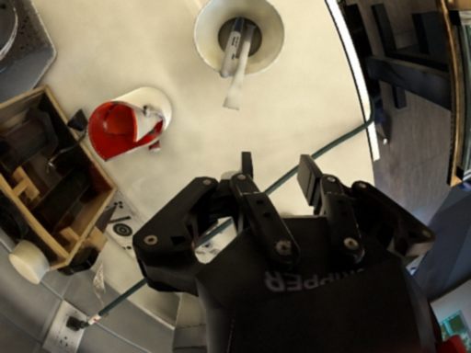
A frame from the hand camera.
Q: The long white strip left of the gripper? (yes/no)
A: yes
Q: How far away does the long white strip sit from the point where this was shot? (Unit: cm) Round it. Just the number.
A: 19
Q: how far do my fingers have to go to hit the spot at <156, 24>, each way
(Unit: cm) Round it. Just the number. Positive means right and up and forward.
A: -14, +14, +19
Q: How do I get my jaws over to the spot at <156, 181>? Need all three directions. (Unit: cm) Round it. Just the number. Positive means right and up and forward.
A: -18, -13, +21
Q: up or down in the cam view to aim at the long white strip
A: up
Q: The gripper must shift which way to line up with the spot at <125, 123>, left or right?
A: left
